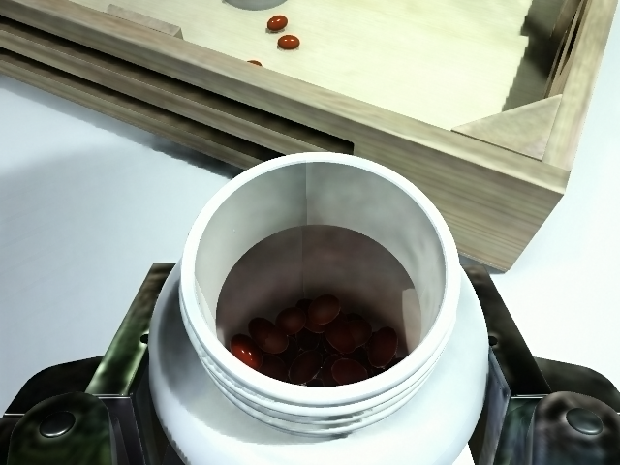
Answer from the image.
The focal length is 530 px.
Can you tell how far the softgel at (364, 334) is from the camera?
It's about 13.6 centimeters away.
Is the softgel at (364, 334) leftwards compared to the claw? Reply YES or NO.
NO.
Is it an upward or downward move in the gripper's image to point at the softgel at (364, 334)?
Shift down.
